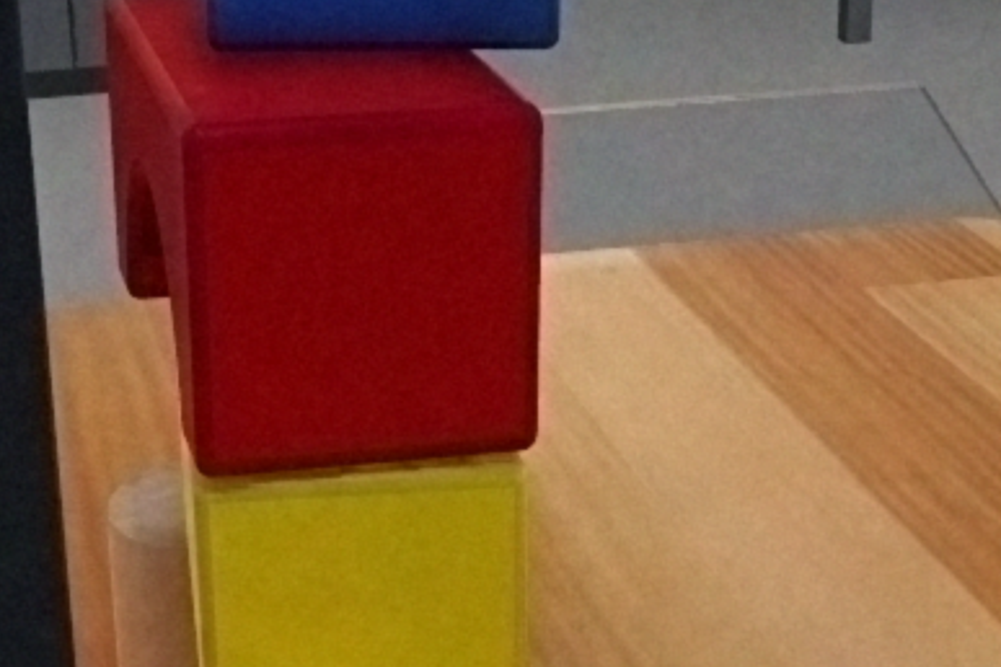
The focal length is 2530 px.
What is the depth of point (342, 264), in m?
0.204
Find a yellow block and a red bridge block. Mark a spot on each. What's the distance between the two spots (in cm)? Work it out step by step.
Yellow block: at (415, 619), depth: about 21.7 cm
Red bridge block: at (332, 303), depth: about 20.5 cm
Offset across the image: about 2.7 cm
Depth offset = 21.7 - 20.5 = 1.2 cm
Straight-line distance = sqrt(offset across the image^2 + depth offset^2) = sqrt(2.7^2 + 1.2^2) = 3.0 cm
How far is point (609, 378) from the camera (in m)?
0.397
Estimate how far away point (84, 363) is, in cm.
41.4
